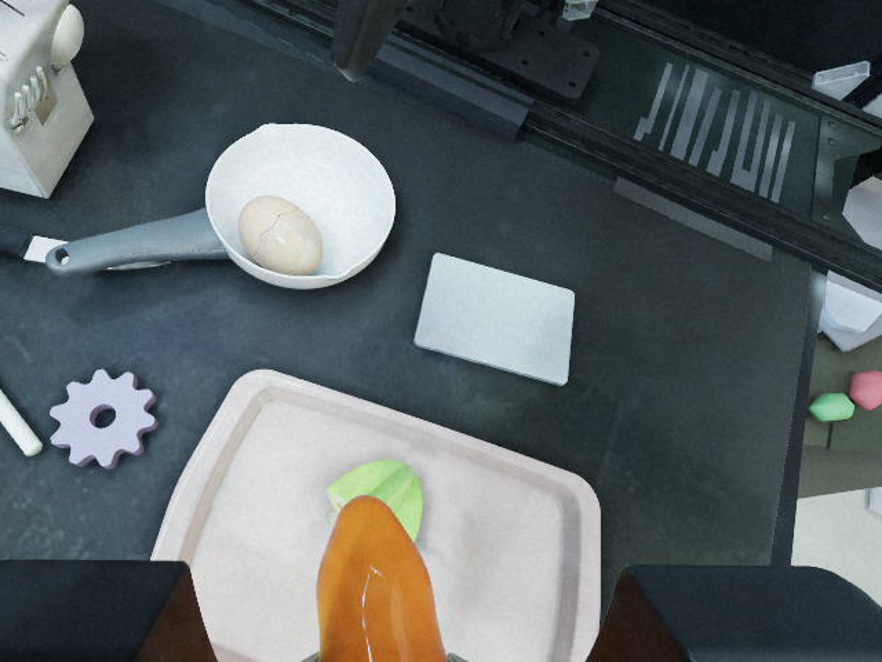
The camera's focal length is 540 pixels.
Prompt: Tell the distance of the fingers tips to the white frying pan @ [343, 167]. (in mm) Number only.
Response: 313

Prompt: Fingertips to the purple toy gear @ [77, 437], what's the distance? (in mm) Number only.
Response: 214

Prompt: In the gripper's own frame, what's the up/down move from the current aim to the black utensil @ [28, 248]? (in mm) Number only. Positive means down.
Response: -73

Prompt: How far do the fingertips need to slide left or right to match up with the white board @ [480, 328]? (in mm) Number only. Positive means right.
Response: 65

